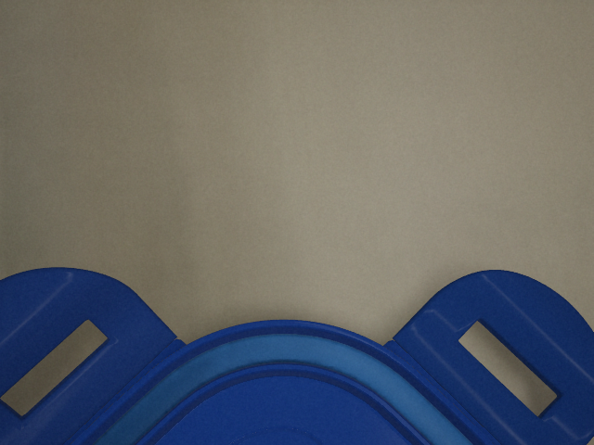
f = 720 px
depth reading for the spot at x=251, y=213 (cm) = 13.4
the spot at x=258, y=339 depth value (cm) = 11.7
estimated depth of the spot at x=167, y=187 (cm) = 13.6
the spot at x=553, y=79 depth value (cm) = 14.5
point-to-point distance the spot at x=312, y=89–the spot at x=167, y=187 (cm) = 3.5
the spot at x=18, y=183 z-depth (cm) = 13.5
